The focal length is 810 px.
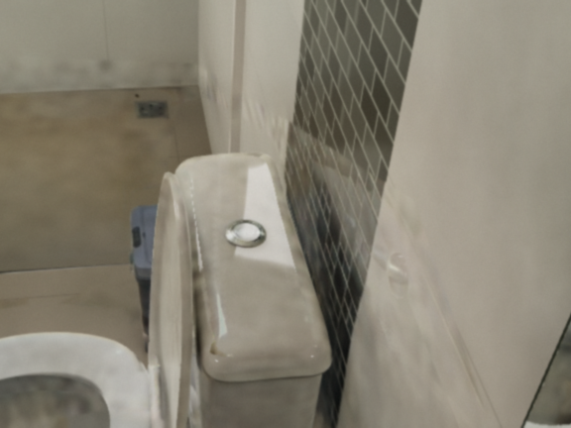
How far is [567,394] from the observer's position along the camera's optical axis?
510mm

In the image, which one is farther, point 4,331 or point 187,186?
point 4,331

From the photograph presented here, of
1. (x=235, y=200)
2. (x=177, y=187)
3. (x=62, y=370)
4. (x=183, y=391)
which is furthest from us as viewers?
(x=62, y=370)

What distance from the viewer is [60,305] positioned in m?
2.029

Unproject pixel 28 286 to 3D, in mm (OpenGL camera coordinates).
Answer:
(-662, -188, -2068)

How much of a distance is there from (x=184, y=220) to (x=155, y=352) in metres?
0.445

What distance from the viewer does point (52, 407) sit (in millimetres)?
1461

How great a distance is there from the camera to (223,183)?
1.199 meters

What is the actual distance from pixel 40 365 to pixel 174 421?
0.301 metres

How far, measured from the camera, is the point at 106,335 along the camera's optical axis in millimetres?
1969

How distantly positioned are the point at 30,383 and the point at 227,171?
547mm

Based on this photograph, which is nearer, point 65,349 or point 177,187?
point 177,187

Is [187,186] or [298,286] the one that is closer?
[298,286]

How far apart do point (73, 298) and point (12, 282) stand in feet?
0.567

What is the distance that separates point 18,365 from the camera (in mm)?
1368

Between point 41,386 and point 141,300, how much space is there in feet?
1.363

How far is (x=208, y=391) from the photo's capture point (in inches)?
38.85

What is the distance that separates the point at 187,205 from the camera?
1162 millimetres

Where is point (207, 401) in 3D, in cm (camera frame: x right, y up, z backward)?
(-9.6, -23.2, -100.1)

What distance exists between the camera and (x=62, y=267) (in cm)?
212.8

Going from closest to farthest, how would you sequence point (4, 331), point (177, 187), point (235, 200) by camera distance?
point (177, 187) < point (235, 200) < point (4, 331)

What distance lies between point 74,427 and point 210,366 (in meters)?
0.639

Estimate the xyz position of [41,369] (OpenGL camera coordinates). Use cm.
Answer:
(-41.8, -26.6, -137.6)
